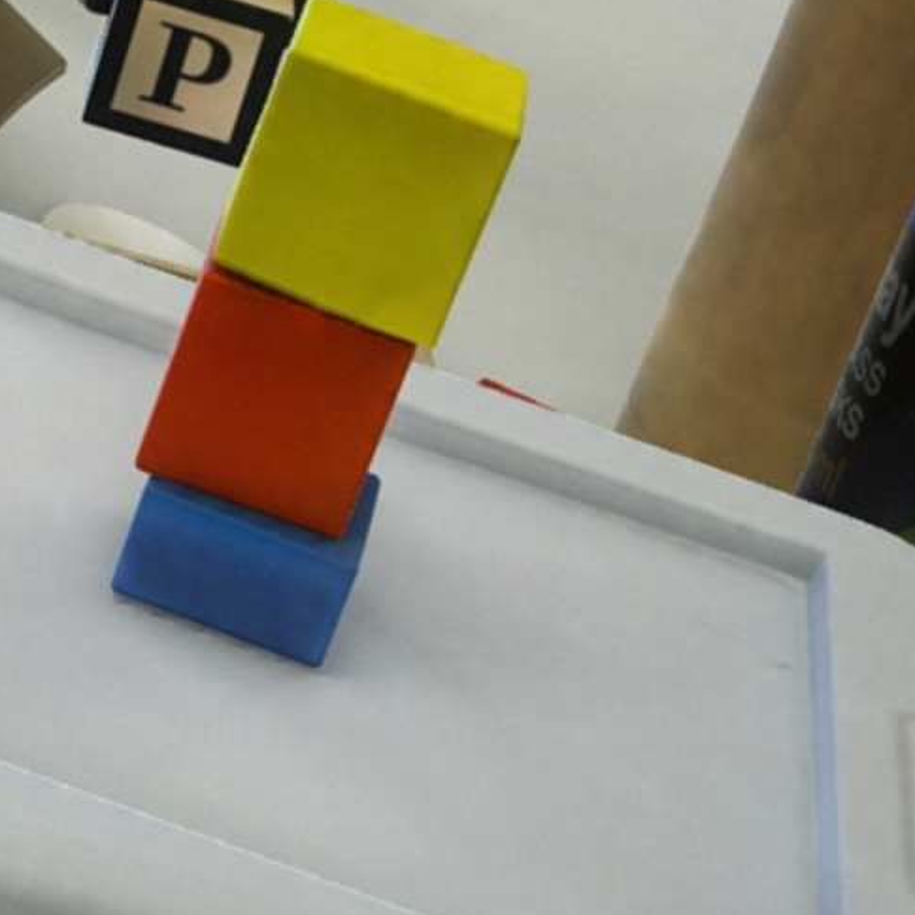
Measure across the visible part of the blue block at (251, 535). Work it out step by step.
Physical size ≈ 3.0 cm
Endpoints: (141, 495), (356, 575)
Size in pixels = √((356 − 141)² + (575 − 495)²) = 229 px
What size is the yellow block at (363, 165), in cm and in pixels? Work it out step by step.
Physical size ≈ 3.1 cm
Endpoints: (258, 123), (488, 215)
Size in pixels = √((488 − 258)² + (215 − 123)²) = 248 px
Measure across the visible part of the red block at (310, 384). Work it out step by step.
Physical size ≈ 2.9 cm
Endpoints: (177, 336), (390, 414)
Size in pixels = √((390 − 177)² + (414 − 336)²) = 227 px
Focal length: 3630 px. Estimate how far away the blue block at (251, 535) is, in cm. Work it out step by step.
Distance = focal length × physical size / size in pixels = 3630 × 3.0 / 229 = 47.6 cm
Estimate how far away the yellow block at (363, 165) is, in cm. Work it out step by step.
Distance = focal length × physical size / size in pixels = 3630 × 3.1 / 248 = 45.4 cm
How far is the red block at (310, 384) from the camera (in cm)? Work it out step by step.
Distance = focal length × physical size / size in pixels = 3630 × 2.9 / 227 = 46.4 cm
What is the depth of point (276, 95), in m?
0.456
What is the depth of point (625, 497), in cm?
56.2
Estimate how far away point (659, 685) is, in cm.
50.8
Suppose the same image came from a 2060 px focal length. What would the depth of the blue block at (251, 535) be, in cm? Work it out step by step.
Distance = focal length × physical size / size in pixels = 2060 × 3.0 / 229 = 27.0 cm
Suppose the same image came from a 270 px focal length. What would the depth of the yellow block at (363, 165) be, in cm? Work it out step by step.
Distance = focal length × physical size / size in pixels = 270 × 3.1 / 248 = 3.4 cm
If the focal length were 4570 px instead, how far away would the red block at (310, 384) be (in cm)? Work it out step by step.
Distance = focal length × physical size / size in pixels = 4570 × 2.9 / 227 = 58.4 cm
